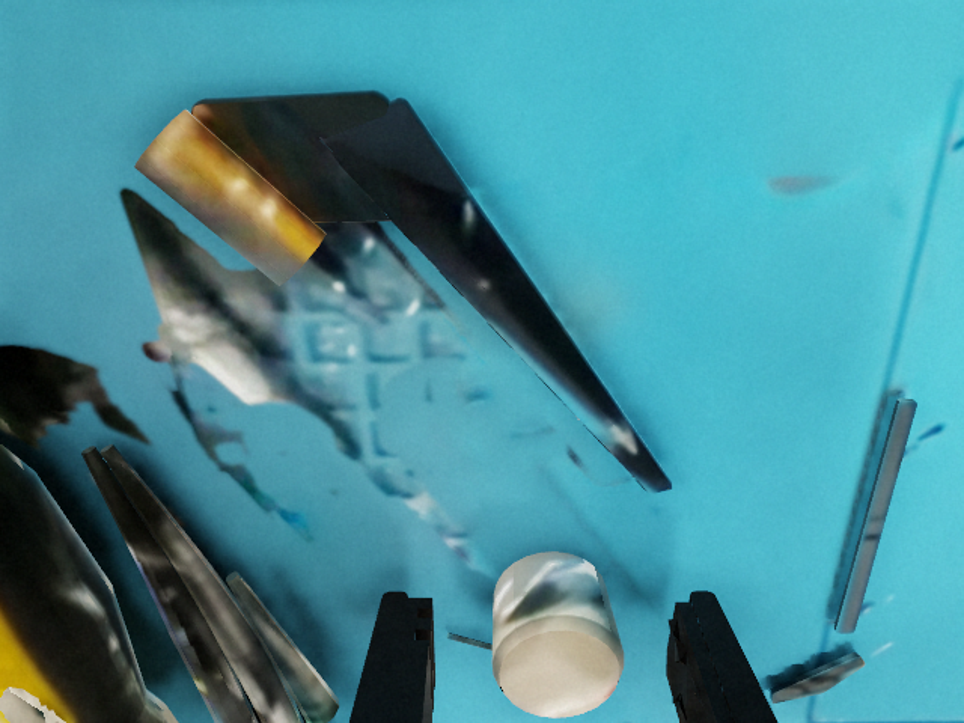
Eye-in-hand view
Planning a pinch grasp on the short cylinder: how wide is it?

Just about 18 millimeters.

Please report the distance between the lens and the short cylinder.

Roughly 105 millimeters from the viewpoint.

